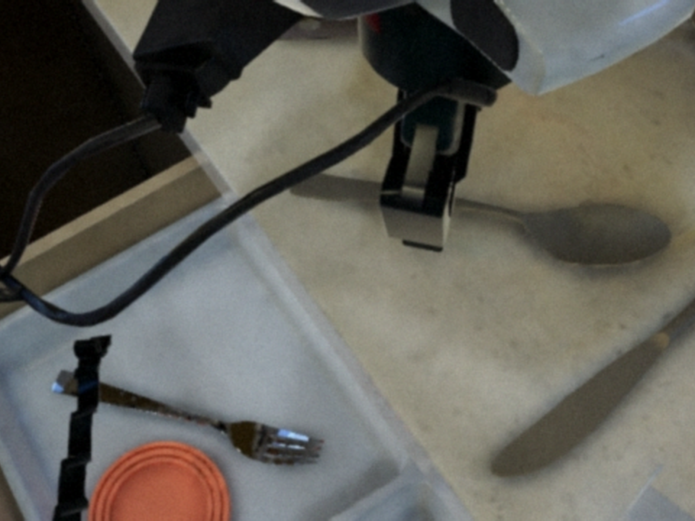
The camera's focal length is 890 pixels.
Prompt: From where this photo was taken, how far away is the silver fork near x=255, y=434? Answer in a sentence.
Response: Judging by eye, the silver fork near x=255, y=434 is 59.6 centimeters from the camera.

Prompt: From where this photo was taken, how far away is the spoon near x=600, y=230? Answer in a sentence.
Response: Judging by eye, the spoon near x=600, y=230 is 47.6 centimeters from the camera.

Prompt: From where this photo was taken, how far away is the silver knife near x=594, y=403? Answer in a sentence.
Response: Judging by eye, the silver knife near x=594, y=403 is 42.6 centimeters from the camera.

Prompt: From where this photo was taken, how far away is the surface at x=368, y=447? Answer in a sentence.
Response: Judging by eye, the surface at x=368, y=447 is 59.2 centimeters from the camera.

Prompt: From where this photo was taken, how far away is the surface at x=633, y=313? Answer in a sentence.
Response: Judging by eye, the surface at x=633, y=313 is 45.5 centimeters from the camera.

